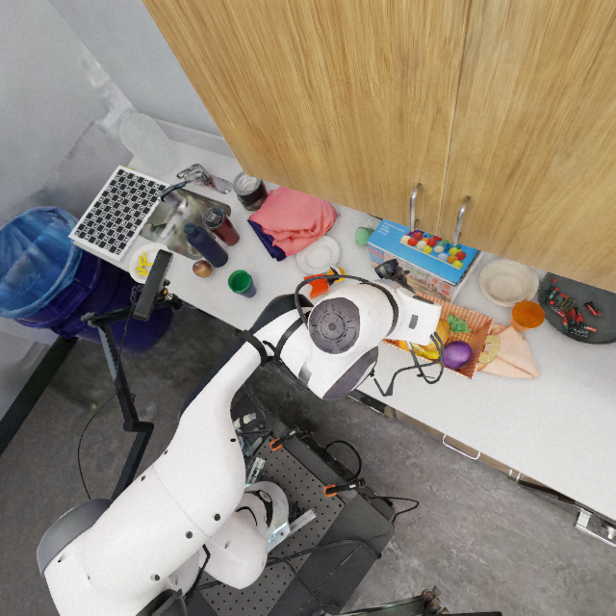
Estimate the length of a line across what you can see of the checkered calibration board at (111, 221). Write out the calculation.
Physical size ≈ 39.4 cm
Opposite edges: (94, 249), (143, 174)
Apparent size = √((143 - 94)² + (249 - 174)²) = 90 px
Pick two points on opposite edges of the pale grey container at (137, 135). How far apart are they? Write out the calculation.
Physical size ≈ 15.5 cm
Opposite edges: (132, 154), (160, 129)
Apparent size = √((160 - 132)² + (154 - 129)²) = 38 px
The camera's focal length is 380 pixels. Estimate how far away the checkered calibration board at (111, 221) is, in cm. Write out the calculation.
Depth = focal length · physical size / apparent size = 380 · 39.4 / 90 = 166.4 cm
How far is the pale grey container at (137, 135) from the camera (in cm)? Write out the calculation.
Depth = focal length · physical size / apparent size = 380 · 15.5 / 38 = 155.0 cm
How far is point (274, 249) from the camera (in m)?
1.366
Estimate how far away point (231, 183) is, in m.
1.532
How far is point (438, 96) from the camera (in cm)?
43.4
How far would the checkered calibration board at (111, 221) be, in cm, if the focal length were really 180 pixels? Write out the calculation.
Depth = focal length · physical size / apparent size = 180 · 39.4 / 90 = 78.8 cm
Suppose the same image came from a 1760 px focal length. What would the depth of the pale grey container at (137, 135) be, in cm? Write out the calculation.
Depth = focal length · physical size / apparent size = 1760 · 15.5 / 38 = 717.9 cm
